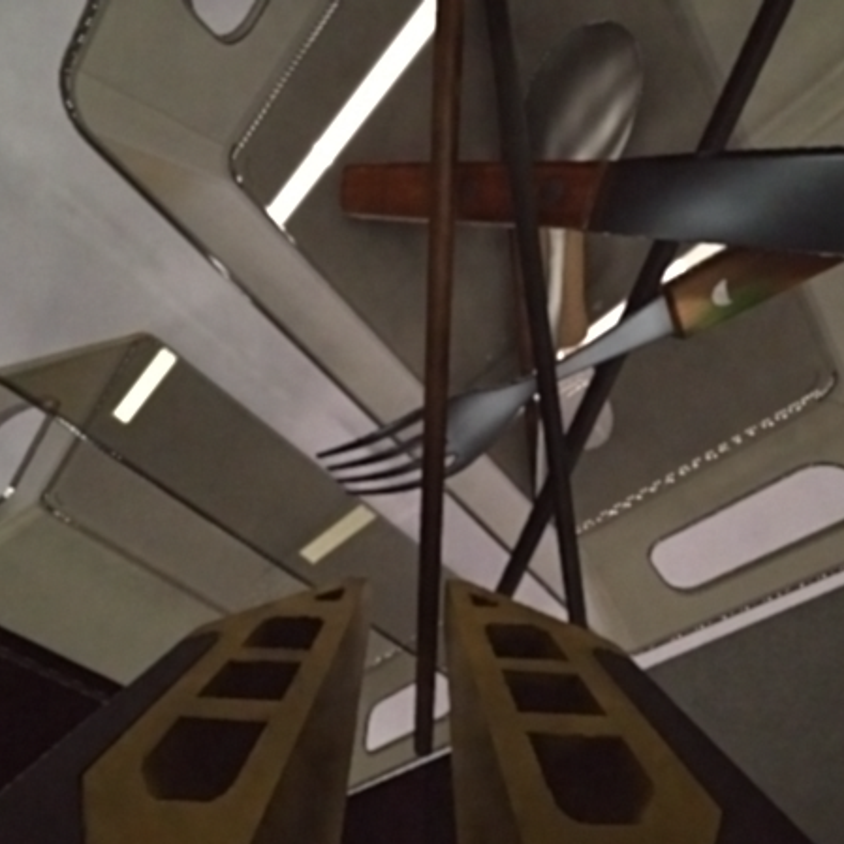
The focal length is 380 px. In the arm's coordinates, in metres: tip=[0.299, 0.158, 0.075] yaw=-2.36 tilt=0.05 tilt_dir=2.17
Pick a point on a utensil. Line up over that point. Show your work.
Utensil: at (572, 286)
Where the gripper would land: (417, 409)
Gap right in the image ≈ 0.060 m
Gap up in the image ≈ 0.062 m
Image right, in the arm's axes = (cos(yaw), sin(yaw)) = (cos(-2.36), sin(-2.36)) = (-0.710, -0.704)
Image up, in the arm's axes = (-sin(yaw), cos(yaw)) = (0.704, -0.710)
Move = gap right × image right + gap up × image up = 0.060 × (-0.710, -0.704) + 0.062 × (0.704, -0.710) = (0.001, -0.086) m
Target = tip + move = (0.299, 0.158) + (0.001, -0.086) = (0.300, 0.072) m
Distance to move = √(0.001² + (-0.086)²) = 0.086 m
Lined up before moving (within 0.02 m)? 0.086 ≥ 0.02, so no
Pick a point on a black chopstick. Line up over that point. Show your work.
Black chopstick: at (540, 339)
Where the gripper would land: (417, 409)
Gap right in the image ≈ 0.031 m
Gap up in the image ≈ 0.055 m
Image right, in the arm's axes = (cos(yaw), sin(yaw)) = (cos(-2.36), sin(-2.36)) = (-0.710, -0.704)
Image up, in the arm's axes = (-sin(yaw), cos(yaw)) = (0.704, -0.710)
Move = gap right × image right + gap up × image up = 0.031 × (-0.710, -0.704) + 0.055 × (0.704, -0.710) = (0.017, -0.061) m
Target = tip + move = (0.299, 0.158) + (0.017, -0.061) = (0.316, 0.097) m
Distance to move = √(0.017² + (-0.061)²) = 0.063 m
Lined up before moving (within 0.02 m)? 0.063 ≥ 0.02, so no
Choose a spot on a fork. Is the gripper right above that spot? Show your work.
Fork: at (735, 279)
Where the gripper would land: (417, 409)
Gap right in the image ≈ 0.070 m
Gap up in the image ≈ 0.069 m
Image right, in the arm's axes = (cos(yaw), sin(yaw)) = (cos(-2.36), sin(-2.36)) = (-0.710, -0.704)
Image up, in the arm's axes = (-sin(yaw), cos(yaw)) = (0.704, -0.710)
Move = gap right × image right + gap up × image up = 0.070 × (-0.710, -0.704) + 0.069 × (0.704, -0.710) = (-0.001, -0.098) m
Target = tip + move = (0.299, 0.158) + (-0.001, -0.098) = (0.298, 0.060) m
Distance to move = √((-0.001)² + (-0.098)²) = 0.098 m
Lined up (within 0.02 m)? 0.098 ≥ 0.02, so no
